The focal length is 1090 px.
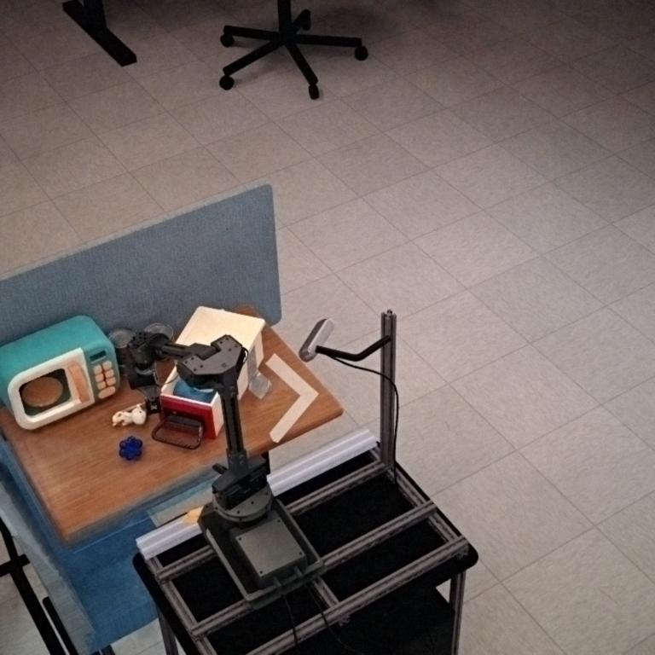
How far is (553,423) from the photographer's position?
9.890 ft

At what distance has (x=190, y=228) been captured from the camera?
87.54 inches

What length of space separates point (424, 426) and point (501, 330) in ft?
1.528

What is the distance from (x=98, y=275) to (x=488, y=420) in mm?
1302

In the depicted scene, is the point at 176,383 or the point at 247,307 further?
the point at 247,307

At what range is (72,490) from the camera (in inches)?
79.73

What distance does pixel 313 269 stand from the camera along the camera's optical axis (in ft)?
11.635

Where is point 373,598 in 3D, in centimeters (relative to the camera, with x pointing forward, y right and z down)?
(184.5, 7.7, 45.8)

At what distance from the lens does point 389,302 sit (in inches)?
134.39

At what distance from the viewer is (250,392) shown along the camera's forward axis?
7.227ft

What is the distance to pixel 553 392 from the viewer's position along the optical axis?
3102mm

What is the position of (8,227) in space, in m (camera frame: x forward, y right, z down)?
(3.761, -1.101, -0.345)

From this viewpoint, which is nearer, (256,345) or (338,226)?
(256,345)

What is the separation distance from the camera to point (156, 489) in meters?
2.023

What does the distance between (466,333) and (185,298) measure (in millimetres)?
1212

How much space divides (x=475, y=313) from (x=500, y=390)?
1.101 feet

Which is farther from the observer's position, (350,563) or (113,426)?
(113,426)
